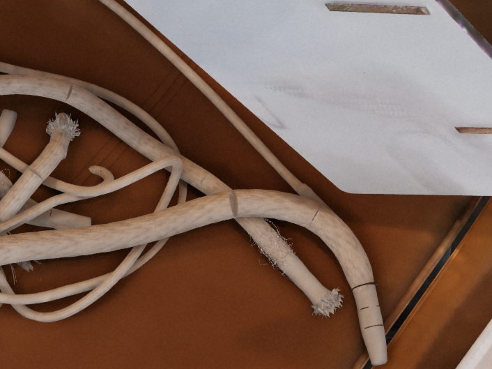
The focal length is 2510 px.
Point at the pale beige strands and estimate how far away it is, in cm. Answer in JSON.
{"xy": [14, 222], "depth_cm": 163.8}
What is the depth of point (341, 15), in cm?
133.0
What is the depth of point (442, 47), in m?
1.33
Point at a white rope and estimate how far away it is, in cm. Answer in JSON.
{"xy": [143, 142], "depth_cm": 167.8}
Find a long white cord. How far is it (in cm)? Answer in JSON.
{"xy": [255, 141], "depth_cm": 169.2}
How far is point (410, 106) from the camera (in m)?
1.41
